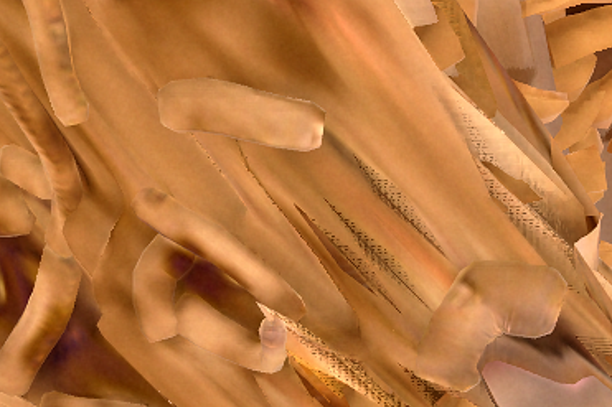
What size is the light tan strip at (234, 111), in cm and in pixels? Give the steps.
Actual span ≈ 3.8 cm
Edges: (158, 99), (323, 126)
Span in the image = √((323 − 158)² + (126 − 99)²) = 167 px
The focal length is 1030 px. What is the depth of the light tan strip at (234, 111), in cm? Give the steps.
Distance = focal length × actual span / span in the image = 1030 × 3.8 / 167 = 23.4 cm
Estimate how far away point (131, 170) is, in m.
0.264
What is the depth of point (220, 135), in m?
0.240
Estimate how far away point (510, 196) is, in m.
0.262
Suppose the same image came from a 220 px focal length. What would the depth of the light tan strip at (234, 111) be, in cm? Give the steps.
Distance = focal length × actual span / span in the image = 220 × 3.8 / 167 = 5.0 cm
